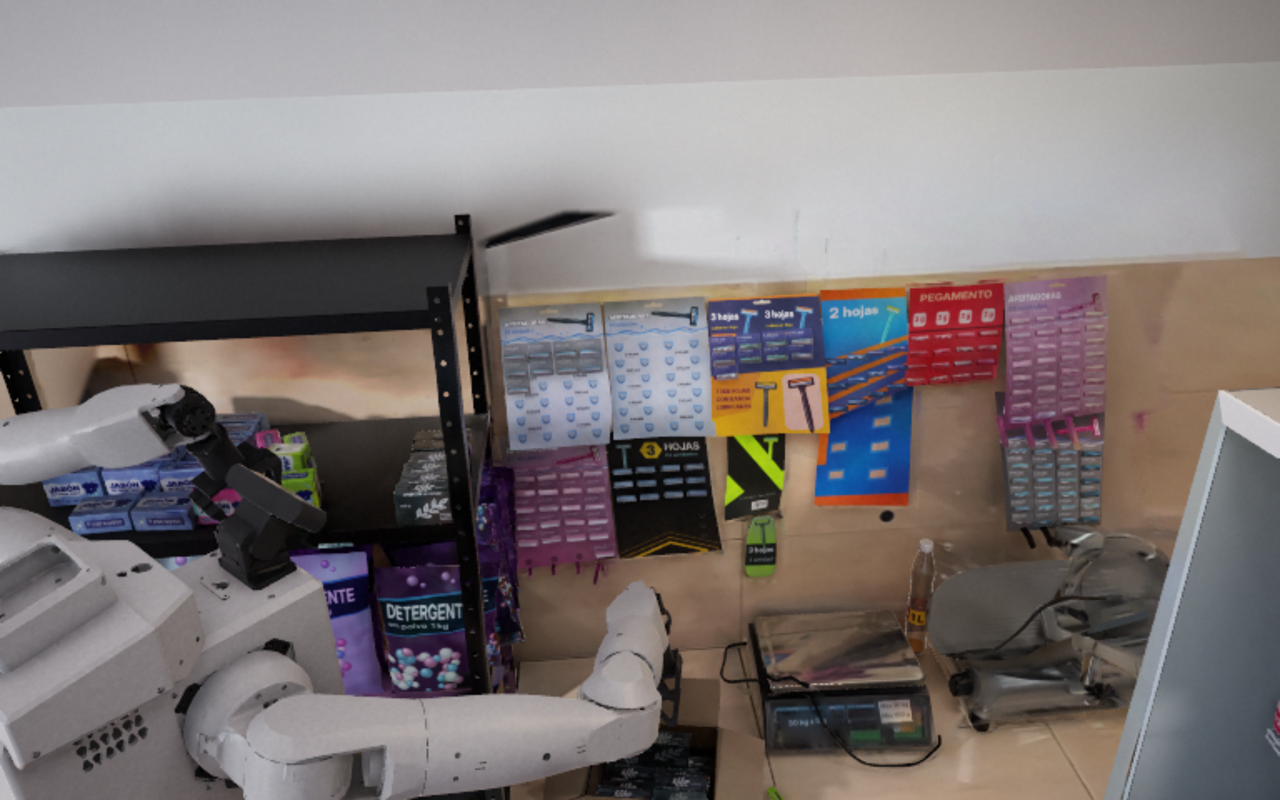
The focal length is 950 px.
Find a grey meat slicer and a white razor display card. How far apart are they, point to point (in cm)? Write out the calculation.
Grey meat slicer: pixel (1092, 645), depth ~ 199.5 cm
White razor display card: pixel (572, 342), depth ~ 192.1 cm
Gap across the image ~ 125.1 cm
Depth gap = 199.5 - 192.1 = 7.4 cm
Distance = sqrt(gap across the image**2 + depth gap**2) = sqrt(125.1**2 + 7.4**2) = 125.3 cm
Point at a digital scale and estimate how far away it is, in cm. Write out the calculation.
Location: (907, 725)
Edge pixels: (823, 720), (933, 715)
Apparent size = sqrt((933 - 823)**2 + (720 - 715)**2) = 110 px
Actual size ~ 23.1 cm
Depth = focal length * actual size / apparent size = 950 * 23.1 / 110 = 199.5 cm
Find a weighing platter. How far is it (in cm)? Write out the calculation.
Location: (805, 645)
Edge pixels: (761, 654), (911, 647)
Apparent size = sqrt((911 - 761)**2 + (654 - 647)**2) = 150 px
Actual size ~ 33.2 cm
Depth = focal length * actual size / apparent size = 950 * 33.2 / 150 = 210.3 cm
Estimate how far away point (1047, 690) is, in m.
2.04
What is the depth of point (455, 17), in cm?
165.7
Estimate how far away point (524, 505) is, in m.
2.07
